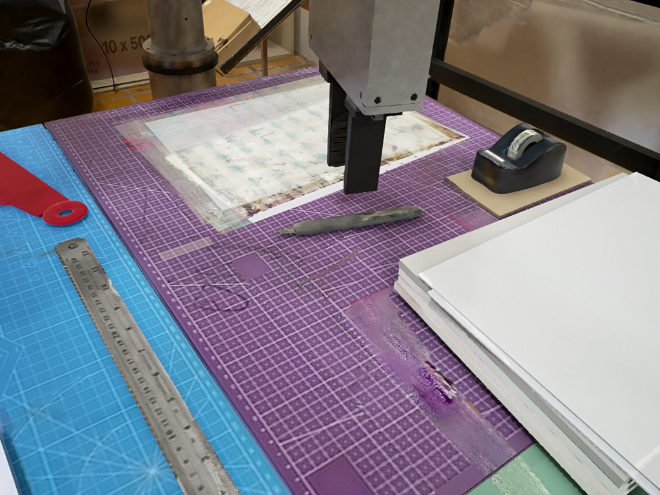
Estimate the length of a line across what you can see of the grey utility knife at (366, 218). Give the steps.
Physical size ≈ 14.2 cm
Edge pixels: (275, 232), (422, 210)
Size in the image = √((422 − 275)² + (232 − 210)²) = 149 px
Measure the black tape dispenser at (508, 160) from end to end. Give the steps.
Physical size ≈ 9.7 cm
Edge pixels: (471, 174), (563, 142)
Size in the image = √((563 − 471)² + (174 − 142)²) = 97 px
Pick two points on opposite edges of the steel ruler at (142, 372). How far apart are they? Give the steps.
Physical size ≈ 2.6 cm
Edge pixels: (125, 383), (160, 362)
Size in the image = √((160 − 125)² + (383 − 362)²) = 41 px
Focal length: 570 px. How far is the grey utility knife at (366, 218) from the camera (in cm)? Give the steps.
Distance from the camera = focal length × physical size / size in the image = 570 × 14.2 / 149 = 54.3 cm
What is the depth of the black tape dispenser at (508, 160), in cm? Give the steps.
Distance from the camera = focal length × physical size / size in the image = 570 × 9.7 / 97 = 57.0 cm
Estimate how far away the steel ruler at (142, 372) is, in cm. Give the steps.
Distance from the camera = focal length × physical size / size in the image = 570 × 2.6 / 41 = 36.1 cm
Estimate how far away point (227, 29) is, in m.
1.674
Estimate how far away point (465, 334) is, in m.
0.387
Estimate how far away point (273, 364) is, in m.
0.398
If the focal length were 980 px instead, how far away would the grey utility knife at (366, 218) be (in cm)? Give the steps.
Distance from the camera = focal length × physical size / size in the image = 980 × 14.2 / 149 = 93.4 cm
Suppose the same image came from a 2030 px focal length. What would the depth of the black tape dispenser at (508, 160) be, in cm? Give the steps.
Distance from the camera = focal length × physical size / size in the image = 2030 × 9.7 / 97 = 203.0 cm
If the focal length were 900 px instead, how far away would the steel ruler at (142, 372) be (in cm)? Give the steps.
Distance from the camera = focal length × physical size / size in the image = 900 × 2.6 / 41 = 57.1 cm
